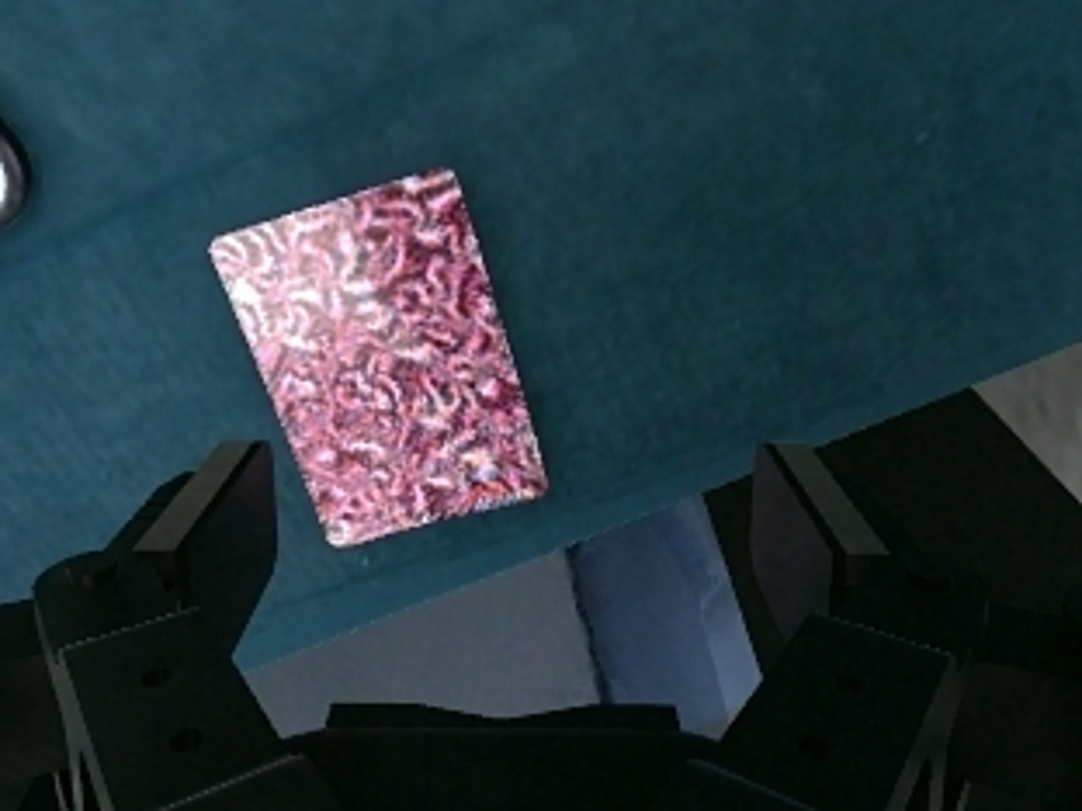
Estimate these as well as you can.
> What's the minimum gripper opening that fits around the pink patterned card located at (417, 407) (centimeters)? Roughly is fine.
roughly 6 cm
> Guess how far the pink patterned card located at (417, 407) is from the lens. I need it in centimeters. Roughly is fine.
That's 24 cm.
